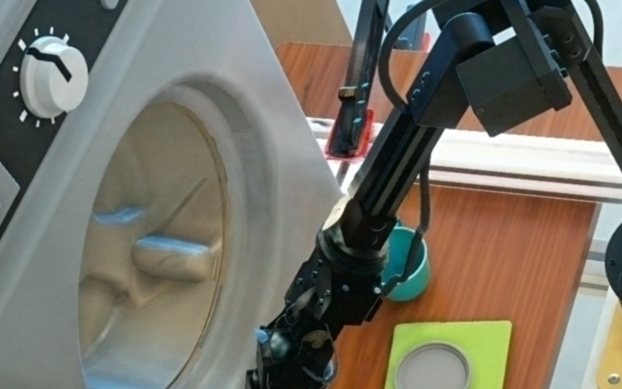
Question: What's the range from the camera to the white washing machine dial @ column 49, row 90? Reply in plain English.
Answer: It's roughly 81.7 cm from the lens.

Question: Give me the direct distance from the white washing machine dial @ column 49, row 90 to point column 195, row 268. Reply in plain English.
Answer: Estimated: 32.2 cm.

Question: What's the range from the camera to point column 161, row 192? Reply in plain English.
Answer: I'd estimate 113.1 cm.

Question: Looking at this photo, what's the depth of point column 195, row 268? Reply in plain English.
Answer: It's about 110.8 cm away.

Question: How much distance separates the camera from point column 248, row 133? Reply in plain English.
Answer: Its depth is about 107.7 cm.

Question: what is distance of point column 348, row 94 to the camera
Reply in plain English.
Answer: 123.6 cm or so.

